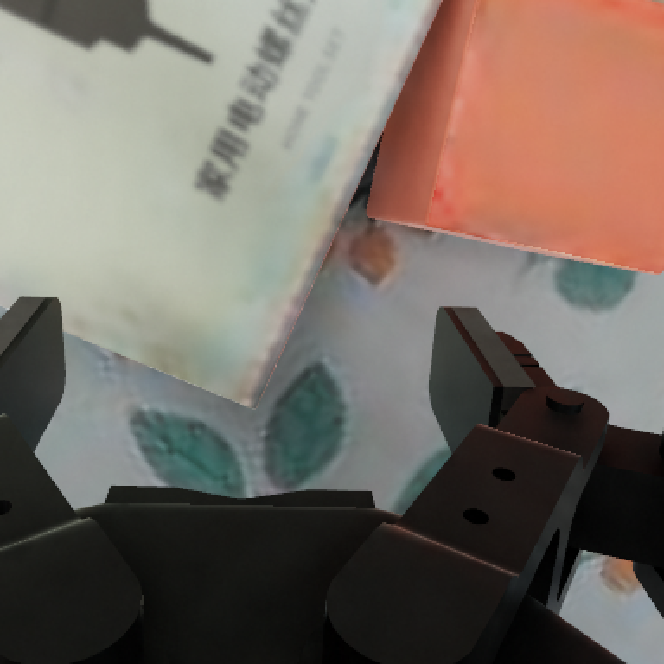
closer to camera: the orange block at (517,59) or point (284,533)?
Point (284,533).
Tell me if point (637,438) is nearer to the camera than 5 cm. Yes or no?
No.
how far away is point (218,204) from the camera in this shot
Approximately 20.1 cm.
